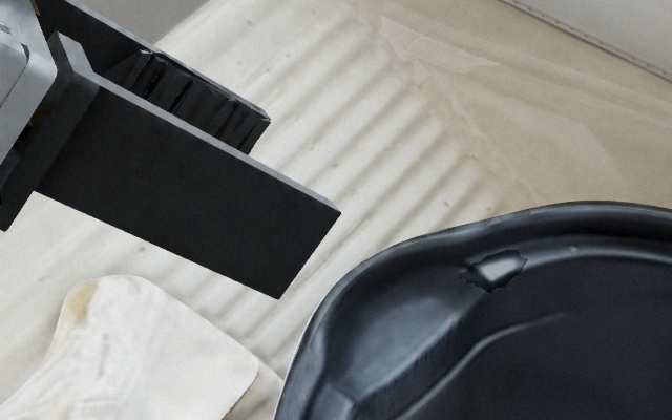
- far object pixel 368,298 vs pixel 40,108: pixel 368,298
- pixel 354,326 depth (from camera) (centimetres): 50
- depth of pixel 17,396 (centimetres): 49
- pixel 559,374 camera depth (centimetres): 57
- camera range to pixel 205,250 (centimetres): 28
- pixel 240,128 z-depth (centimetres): 33
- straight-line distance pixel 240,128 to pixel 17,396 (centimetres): 22
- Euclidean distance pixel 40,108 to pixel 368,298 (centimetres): 29
